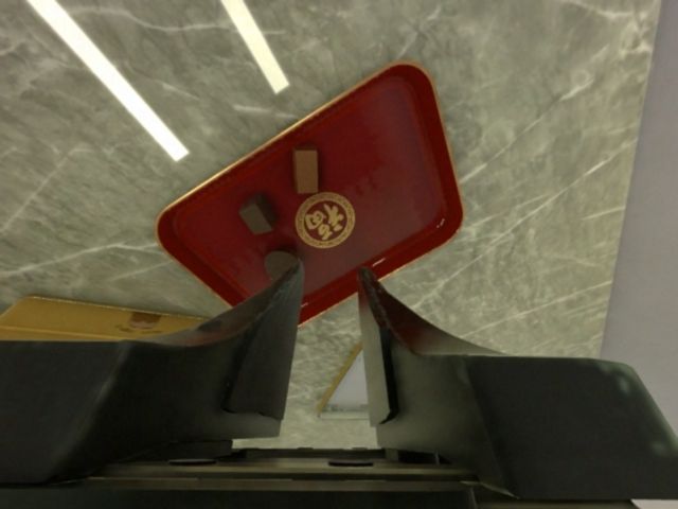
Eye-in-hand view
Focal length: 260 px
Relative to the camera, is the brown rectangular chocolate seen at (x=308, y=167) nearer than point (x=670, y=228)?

yes

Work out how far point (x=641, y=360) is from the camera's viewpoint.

0.451 metres, roughly.

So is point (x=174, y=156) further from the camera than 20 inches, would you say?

no

